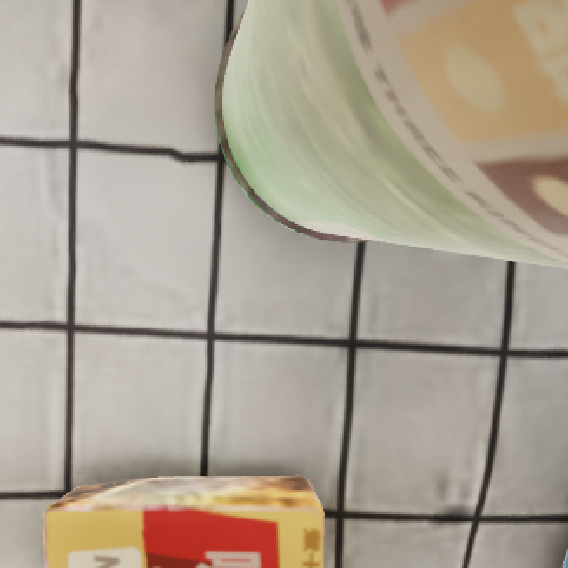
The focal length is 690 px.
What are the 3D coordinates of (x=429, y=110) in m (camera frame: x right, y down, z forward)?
(0.010, -0.012, 0.052)

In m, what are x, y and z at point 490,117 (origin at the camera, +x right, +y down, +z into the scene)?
(0.012, -0.010, 0.045)

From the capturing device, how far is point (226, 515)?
0.166 m

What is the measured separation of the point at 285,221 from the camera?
179 mm

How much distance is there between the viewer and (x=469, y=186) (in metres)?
0.057

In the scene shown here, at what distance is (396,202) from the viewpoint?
0.079m

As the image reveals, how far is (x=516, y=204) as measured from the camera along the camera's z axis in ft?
0.176

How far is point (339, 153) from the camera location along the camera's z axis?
0.081 m

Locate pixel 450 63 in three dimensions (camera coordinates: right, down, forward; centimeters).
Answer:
(1.0, -1.3, 4.5)

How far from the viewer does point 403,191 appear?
0.073 metres

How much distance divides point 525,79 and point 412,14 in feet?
0.035

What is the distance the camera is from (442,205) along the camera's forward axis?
0.068 metres

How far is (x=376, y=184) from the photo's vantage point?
3.11 inches

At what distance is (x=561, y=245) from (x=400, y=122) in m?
0.016
